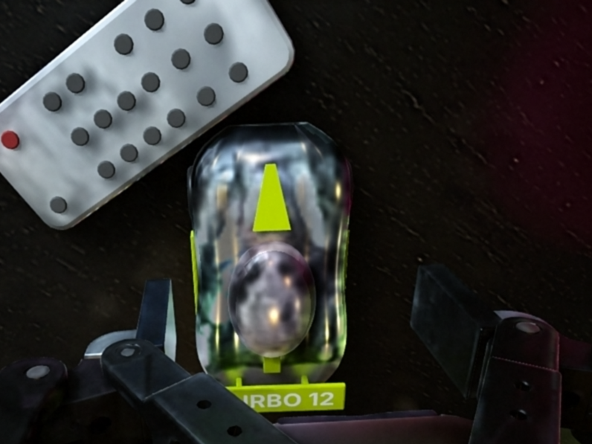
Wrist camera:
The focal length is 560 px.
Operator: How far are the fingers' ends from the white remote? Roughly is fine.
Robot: 0.08 metres
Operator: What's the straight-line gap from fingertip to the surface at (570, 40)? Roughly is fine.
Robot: 0.12 metres
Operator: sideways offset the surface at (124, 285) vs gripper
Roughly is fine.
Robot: left: 0.06 metres
